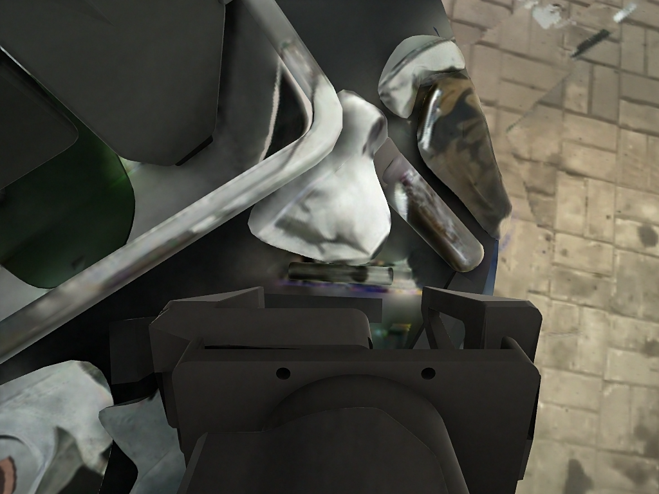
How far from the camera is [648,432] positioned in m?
1.21

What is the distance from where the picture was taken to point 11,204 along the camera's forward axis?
0.885 ft

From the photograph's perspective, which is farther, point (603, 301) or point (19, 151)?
point (603, 301)

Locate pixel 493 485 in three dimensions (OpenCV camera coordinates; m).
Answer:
(0.051, 0.074, 0.125)

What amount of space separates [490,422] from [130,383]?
0.24 metres

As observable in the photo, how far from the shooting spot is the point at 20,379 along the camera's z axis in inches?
8.34

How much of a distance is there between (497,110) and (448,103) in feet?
3.71

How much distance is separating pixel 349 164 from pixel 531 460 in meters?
1.27

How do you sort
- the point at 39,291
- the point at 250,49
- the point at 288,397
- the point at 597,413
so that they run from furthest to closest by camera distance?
the point at 597,413
the point at 39,291
the point at 250,49
the point at 288,397

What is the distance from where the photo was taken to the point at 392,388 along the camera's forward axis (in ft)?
0.35

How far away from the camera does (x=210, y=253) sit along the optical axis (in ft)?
0.95

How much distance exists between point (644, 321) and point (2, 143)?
1.59 m

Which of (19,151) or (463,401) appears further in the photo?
(19,151)

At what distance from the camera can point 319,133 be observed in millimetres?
184

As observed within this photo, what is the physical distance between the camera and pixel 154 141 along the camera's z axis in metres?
0.23

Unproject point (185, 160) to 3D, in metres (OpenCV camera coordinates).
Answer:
(-0.103, -0.062, 0.286)

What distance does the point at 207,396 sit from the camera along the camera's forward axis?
0.11 meters

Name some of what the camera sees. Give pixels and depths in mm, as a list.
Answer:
- camouflage rag (468,145): 296 mm
- white rag (415,72): 291 mm
- small grey cylinder (351,271): 252 mm
